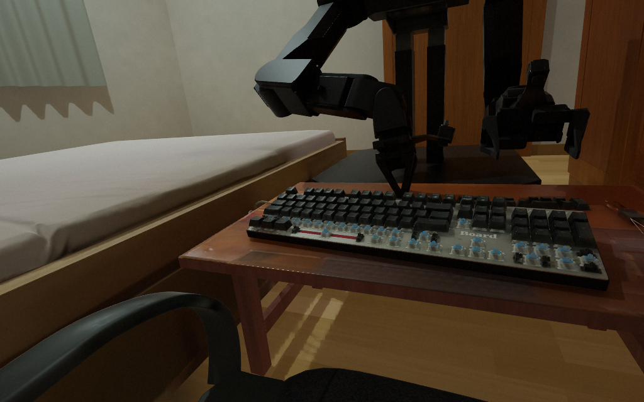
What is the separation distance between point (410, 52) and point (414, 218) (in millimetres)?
729

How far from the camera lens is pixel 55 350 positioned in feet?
0.979

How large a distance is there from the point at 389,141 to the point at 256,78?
1.281 feet

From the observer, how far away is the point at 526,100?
536 mm

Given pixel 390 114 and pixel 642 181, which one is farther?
pixel 642 181

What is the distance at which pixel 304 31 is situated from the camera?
0.844m

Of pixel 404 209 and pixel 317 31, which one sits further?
pixel 317 31

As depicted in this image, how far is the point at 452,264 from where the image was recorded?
367 mm

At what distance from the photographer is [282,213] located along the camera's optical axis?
517 mm

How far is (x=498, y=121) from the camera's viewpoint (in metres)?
0.559

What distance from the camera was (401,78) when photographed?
100.5cm

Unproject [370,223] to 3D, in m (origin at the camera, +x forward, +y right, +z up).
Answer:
(0.449, 0.067, -0.031)

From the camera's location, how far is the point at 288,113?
805 millimetres

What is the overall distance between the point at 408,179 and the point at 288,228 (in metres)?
0.239

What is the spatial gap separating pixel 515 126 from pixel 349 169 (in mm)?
568

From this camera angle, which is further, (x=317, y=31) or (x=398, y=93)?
(x=317, y=31)

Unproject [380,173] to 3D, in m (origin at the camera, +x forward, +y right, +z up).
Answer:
(0.994, 0.179, 0.086)
